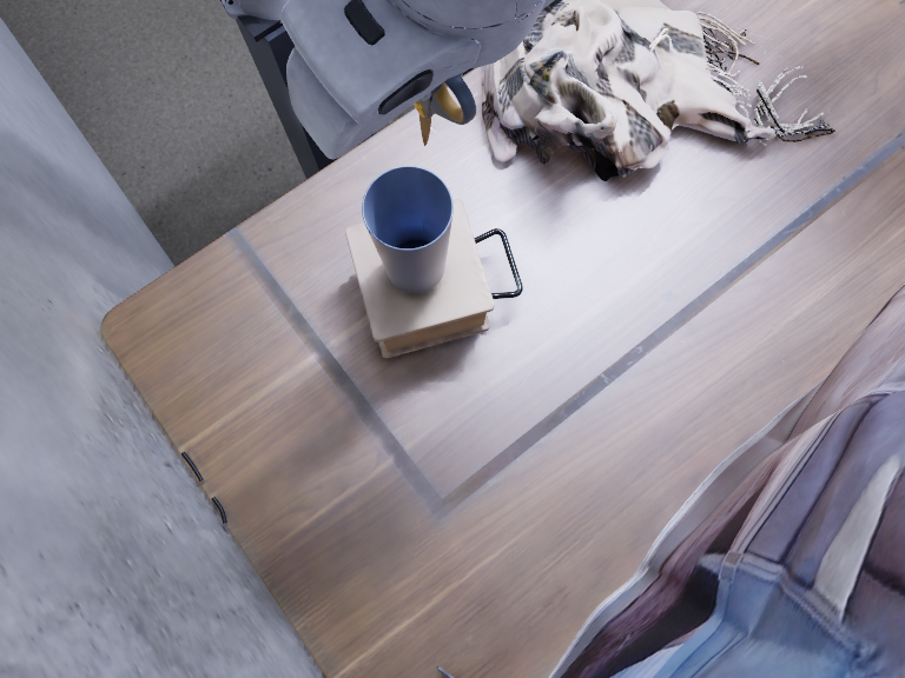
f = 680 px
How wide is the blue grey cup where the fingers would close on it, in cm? 8.1
